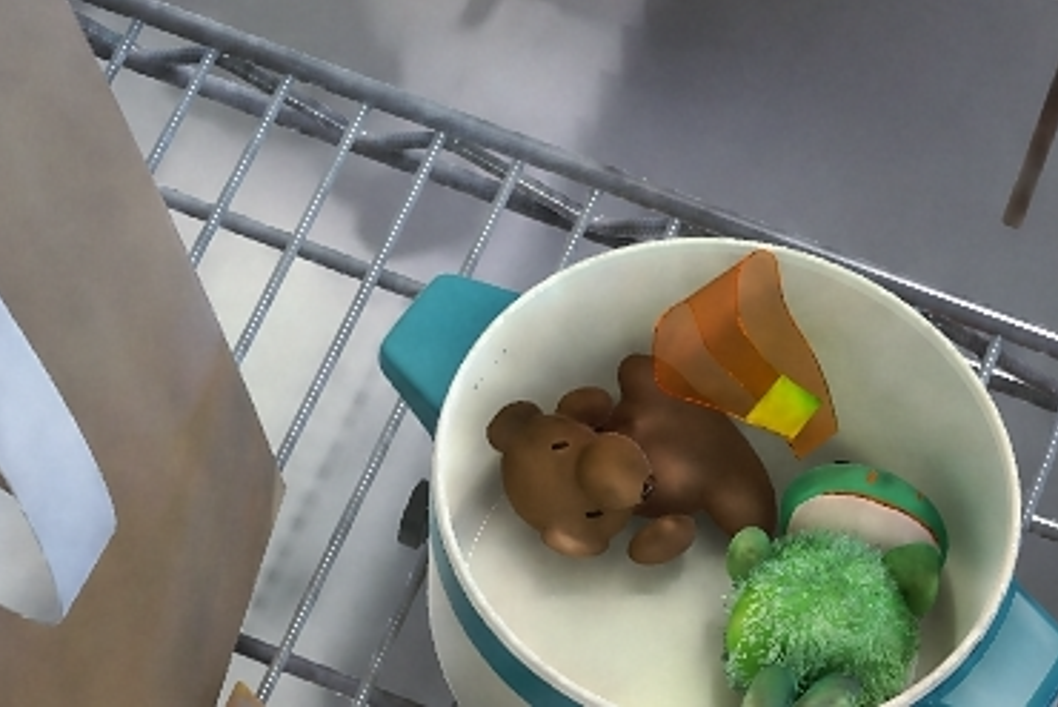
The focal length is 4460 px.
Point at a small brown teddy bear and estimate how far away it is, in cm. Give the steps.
Location: (636, 459)
Edge pixels: (540, 532), (817, 360)
Apparent size = √((817 - 540)² + (532 - 360)²) = 326 px
Physical size ≈ 7.2 cm
Distance = focal length · physical size / apparent size = 4460 · 7.2 / 326 = 98.5 cm
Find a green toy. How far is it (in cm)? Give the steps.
Location: (856, 530)
Edge pixels: (732, 579), (937, 594)
Apparent size = √((937 - 732)² + (594 - 579)²) = 206 px
Physical size ≈ 4.5 cm
Distance = focal length · physical size / apparent size = 4460 · 4.5 / 206 = 97.4 cm
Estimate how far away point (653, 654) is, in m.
0.984
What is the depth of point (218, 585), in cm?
96.9
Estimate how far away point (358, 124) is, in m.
1.069
